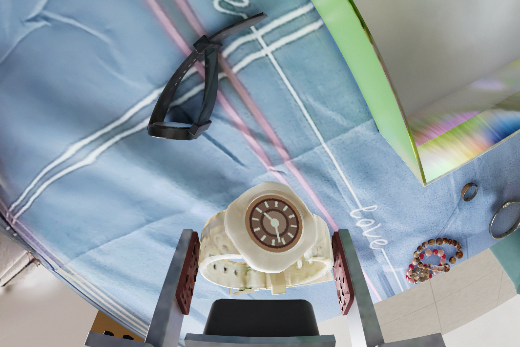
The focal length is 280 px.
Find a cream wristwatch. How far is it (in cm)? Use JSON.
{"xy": [252, 233], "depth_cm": 11.6}
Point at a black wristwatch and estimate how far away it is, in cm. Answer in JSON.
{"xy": [211, 93], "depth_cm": 17.7}
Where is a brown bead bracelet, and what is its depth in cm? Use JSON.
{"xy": [458, 248], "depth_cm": 27.9}
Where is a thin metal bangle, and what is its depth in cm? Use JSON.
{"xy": [513, 227], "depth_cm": 26.8}
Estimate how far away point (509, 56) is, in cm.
16.2
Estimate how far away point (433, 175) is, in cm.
14.8
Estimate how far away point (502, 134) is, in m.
0.132
